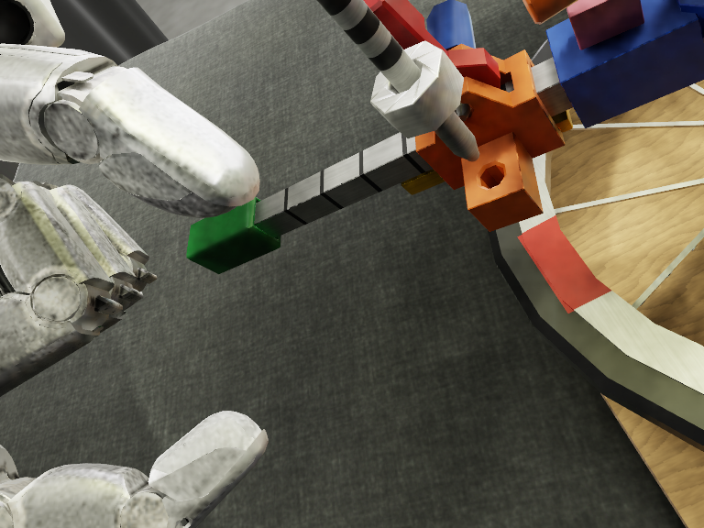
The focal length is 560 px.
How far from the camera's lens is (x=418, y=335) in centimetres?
31.4

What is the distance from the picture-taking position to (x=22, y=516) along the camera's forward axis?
111 mm

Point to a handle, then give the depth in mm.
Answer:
[214,241], 257 mm

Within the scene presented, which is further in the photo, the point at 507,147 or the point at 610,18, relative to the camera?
the point at 507,147

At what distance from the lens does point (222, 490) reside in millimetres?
114

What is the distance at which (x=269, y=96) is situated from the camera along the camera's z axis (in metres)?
0.483

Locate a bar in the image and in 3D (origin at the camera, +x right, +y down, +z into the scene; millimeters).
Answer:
(292, 214), at (-26, -22, 243)

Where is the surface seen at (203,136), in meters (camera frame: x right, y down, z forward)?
(-0.027, -0.024, 0.104)

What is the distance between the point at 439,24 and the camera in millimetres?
196

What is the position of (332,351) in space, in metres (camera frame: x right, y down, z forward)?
(-0.012, 0.052, 0.333)

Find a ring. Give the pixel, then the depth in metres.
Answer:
[423, 97], 0.144 metres

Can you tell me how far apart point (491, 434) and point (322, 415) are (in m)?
0.095

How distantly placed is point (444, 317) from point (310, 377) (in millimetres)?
86

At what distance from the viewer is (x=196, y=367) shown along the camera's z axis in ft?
1.217

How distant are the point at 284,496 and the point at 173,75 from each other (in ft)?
1.439

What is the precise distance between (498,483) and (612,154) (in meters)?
0.184

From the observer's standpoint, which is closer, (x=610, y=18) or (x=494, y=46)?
(x=610, y=18)

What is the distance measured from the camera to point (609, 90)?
0.175 metres

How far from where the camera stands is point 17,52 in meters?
0.106

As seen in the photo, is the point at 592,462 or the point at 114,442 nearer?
the point at 592,462
